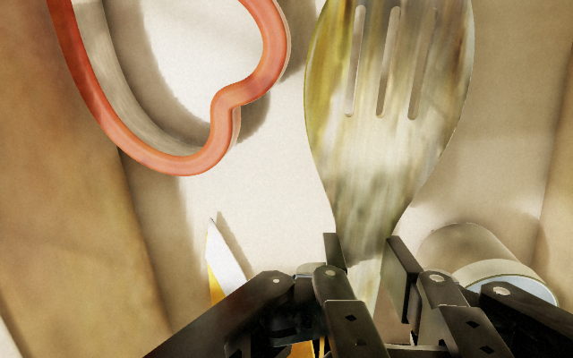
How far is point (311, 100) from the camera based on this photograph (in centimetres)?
13.4

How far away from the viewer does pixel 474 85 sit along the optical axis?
0.615 ft

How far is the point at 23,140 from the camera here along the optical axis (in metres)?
0.14

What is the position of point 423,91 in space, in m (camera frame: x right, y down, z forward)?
(0.052, -0.033, 0.132)

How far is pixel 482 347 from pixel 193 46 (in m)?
0.18

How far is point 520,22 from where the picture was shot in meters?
0.17

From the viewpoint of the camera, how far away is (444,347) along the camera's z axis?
3.53 inches

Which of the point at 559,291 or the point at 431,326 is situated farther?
the point at 559,291

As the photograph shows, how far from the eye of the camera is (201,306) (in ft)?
0.83

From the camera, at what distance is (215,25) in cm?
18.3

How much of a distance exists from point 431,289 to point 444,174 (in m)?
0.12

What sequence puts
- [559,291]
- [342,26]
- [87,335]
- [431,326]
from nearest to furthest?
1. [431,326]
2. [342,26]
3. [87,335]
4. [559,291]

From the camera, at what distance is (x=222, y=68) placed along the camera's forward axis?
191 mm

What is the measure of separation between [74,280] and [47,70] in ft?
0.32

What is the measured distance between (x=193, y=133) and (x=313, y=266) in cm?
11.4

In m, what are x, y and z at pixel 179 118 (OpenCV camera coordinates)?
(-0.062, -0.035, 0.202)

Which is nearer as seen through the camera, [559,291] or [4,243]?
[4,243]

